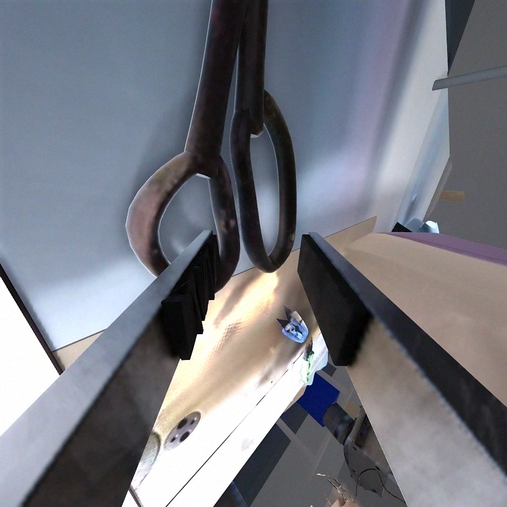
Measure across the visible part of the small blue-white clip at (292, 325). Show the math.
True size ≈ 2.5 cm
Opposite edges: (287, 336), (298, 314)
Size in pixels = √((298 - 287)² + (336 - 314)²) = 25 px
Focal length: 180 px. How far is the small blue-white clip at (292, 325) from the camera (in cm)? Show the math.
Distance from the camera = focal length × true size / size in pixels = 180 × 2.5 / 25 = 18.0 cm
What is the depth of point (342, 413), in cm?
42.8
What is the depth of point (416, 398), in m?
0.026
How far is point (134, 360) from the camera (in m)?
0.030
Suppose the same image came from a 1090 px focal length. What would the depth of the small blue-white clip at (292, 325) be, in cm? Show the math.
Distance from the camera = focal length × true size / size in pixels = 1090 × 2.5 / 25 = 109.0 cm
